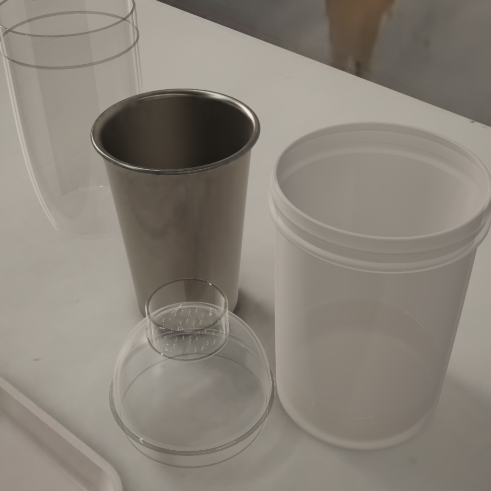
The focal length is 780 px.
(1) To pick up the clear dome cap, how wide is it across?
Solution: about 8.2 cm
(2) Given the clear dome cap and the translucent plastic container seen at (360, 249), return the one closer to the camera.
Solution: the translucent plastic container
(3) How far do you reckon the translucent plastic container seen at (360, 249) is from the clear dome cap seen at (193, 358)?
Solution: about 10.6 cm
(4) Depth to the silver metal cup seen at (160, 138), please.
Solution: about 46.2 cm
